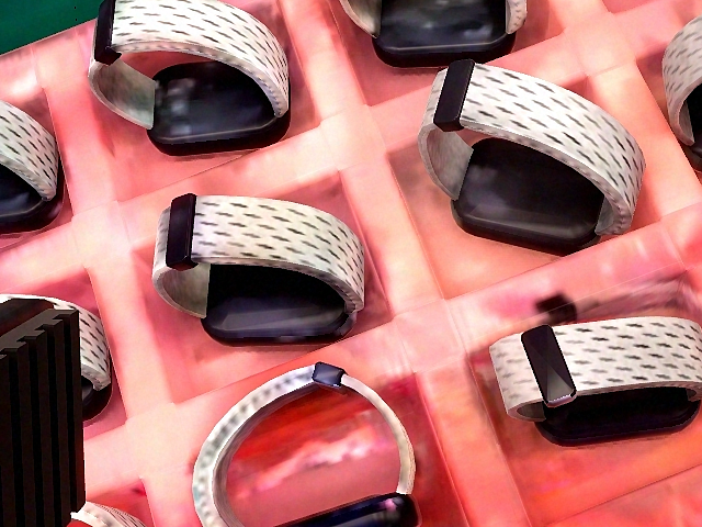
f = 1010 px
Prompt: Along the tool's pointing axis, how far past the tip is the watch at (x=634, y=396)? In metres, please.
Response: For the fingertips to be even with the watch at (x=634, y=396), the arm must advance 0.193 m.

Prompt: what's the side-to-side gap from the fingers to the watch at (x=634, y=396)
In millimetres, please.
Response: Centering the tool tip on the watch at (x=634, y=396) calls for a sideways translation of 62 mm right.

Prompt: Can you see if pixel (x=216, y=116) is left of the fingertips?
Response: yes

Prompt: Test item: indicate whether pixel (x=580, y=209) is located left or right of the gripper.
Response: Measured against the claw, pixel (x=580, y=209) lies right.

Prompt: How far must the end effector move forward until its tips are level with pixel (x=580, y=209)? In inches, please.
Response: Measured along the approach axis, the fingertips are short of pixel (x=580, y=209) by 8.9 in.

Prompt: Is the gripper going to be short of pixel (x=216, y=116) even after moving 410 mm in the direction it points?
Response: no

